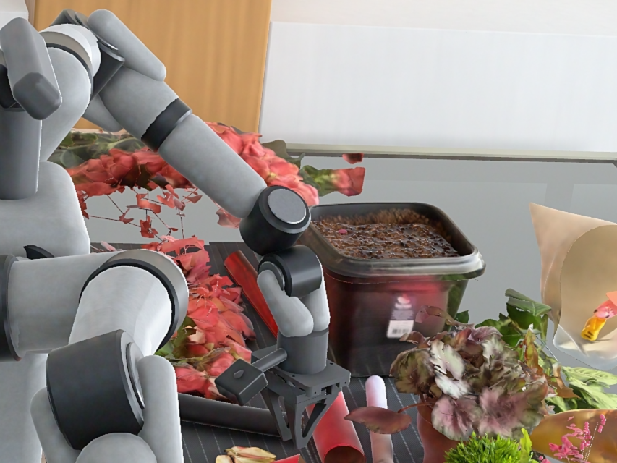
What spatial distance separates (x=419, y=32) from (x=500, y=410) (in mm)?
1324

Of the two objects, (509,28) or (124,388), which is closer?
(124,388)

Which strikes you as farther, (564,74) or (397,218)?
(564,74)

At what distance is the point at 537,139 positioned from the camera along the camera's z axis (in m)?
4.093

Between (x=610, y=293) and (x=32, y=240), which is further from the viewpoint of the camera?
(x=610, y=293)

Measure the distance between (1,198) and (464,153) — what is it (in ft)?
6.039

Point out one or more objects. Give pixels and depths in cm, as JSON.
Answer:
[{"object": "potted begonia", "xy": [453, 398], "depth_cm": 280.0}]

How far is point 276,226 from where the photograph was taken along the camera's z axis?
2.581 meters

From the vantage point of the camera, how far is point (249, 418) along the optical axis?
289.9 centimetres

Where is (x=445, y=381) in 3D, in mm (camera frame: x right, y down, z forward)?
(159, 174, 2750)

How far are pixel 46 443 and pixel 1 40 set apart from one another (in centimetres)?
52.6

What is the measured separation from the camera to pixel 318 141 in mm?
4008

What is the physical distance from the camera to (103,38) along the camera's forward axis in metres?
2.576

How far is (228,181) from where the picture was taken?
259.6cm

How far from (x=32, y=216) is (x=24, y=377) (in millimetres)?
156

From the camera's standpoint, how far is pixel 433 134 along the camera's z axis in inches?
159.36

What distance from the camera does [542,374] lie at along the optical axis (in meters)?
2.796

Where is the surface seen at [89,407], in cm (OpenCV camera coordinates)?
(-16.8, 13.5, 180.9)
